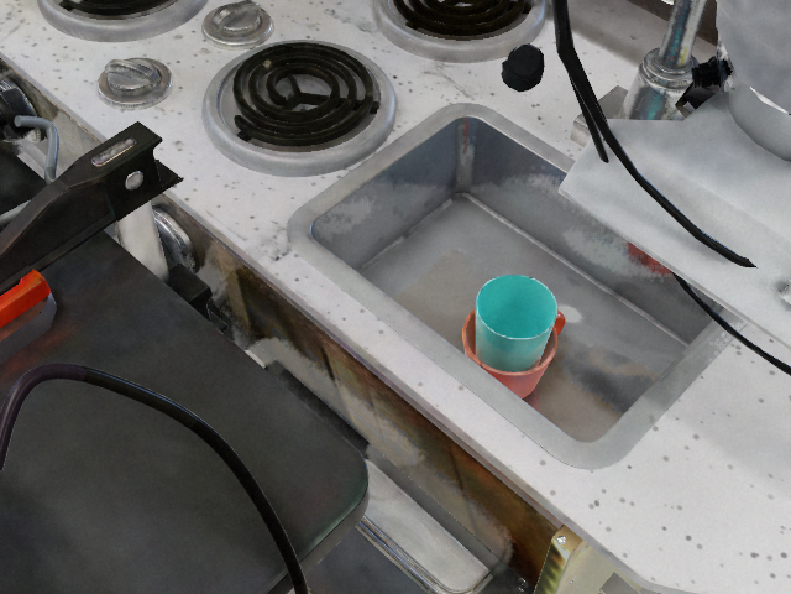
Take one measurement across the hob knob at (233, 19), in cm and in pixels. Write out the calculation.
Real span ≈ 3.6 cm
Edge pixels: (211, 25), (258, 14)
Span in pixels = sqrt((258 - 211)^2 + (25 - 14)^2) = 48 px
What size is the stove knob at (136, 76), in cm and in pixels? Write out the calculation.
Real span ≈ 3.7 cm
Edge pixels: (107, 78), (159, 75)
Span in pixels = sqrt((159 - 107)^2 + (78 - 75)^2) = 52 px
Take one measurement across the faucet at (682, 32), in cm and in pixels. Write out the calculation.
Real span ≈ 1.9 cm
Edge pixels: (666, 27), (697, 37)
Span in pixels = sqrt((697 - 666)^2 + (37 - 27)^2) = 33 px
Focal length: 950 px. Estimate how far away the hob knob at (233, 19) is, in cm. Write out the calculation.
Depth = focal length * real span / span in pixels = 950 * 3.6 / 48 = 71.2 cm
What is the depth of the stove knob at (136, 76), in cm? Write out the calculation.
Depth = focal length * real span / span in pixels = 950 * 3.7 / 52 = 67.6 cm
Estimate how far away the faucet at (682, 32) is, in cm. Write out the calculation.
Depth = focal length * real span / span in pixels = 950 * 1.9 / 33 = 54.7 cm
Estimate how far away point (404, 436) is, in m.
0.565
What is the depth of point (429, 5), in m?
0.722
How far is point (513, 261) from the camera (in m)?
0.673
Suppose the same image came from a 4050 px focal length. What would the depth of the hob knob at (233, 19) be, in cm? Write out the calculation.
Depth = focal length * real span / span in pixels = 4050 * 3.6 / 48 = 303.8 cm
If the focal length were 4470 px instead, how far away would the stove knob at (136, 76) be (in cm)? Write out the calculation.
Depth = focal length * real span / span in pixels = 4470 * 3.7 / 52 = 318.1 cm
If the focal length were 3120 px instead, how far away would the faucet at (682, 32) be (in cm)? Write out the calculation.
Depth = focal length * real span / span in pixels = 3120 * 1.9 / 33 = 179.6 cm
